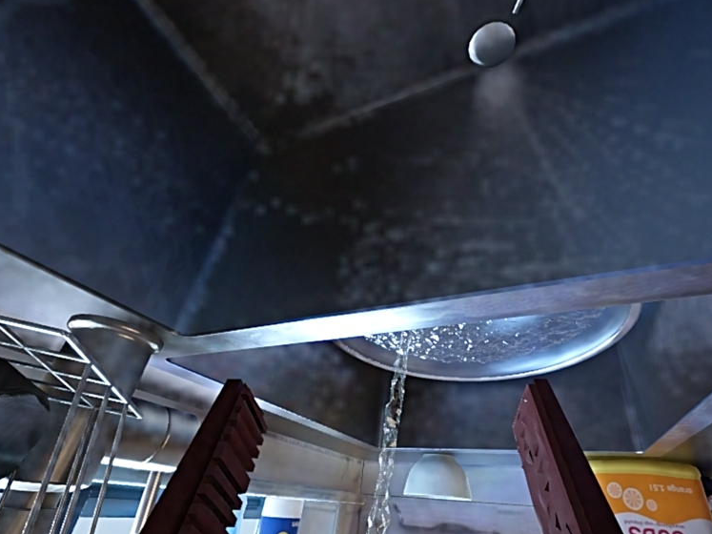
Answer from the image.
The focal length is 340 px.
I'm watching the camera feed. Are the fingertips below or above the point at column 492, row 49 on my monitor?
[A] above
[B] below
B

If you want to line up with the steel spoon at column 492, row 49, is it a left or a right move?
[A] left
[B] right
B

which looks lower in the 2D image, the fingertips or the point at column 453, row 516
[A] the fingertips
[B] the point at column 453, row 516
B

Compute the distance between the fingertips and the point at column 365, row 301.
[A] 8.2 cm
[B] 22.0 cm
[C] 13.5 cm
A

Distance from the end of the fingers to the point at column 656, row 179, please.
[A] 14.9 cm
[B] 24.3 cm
A

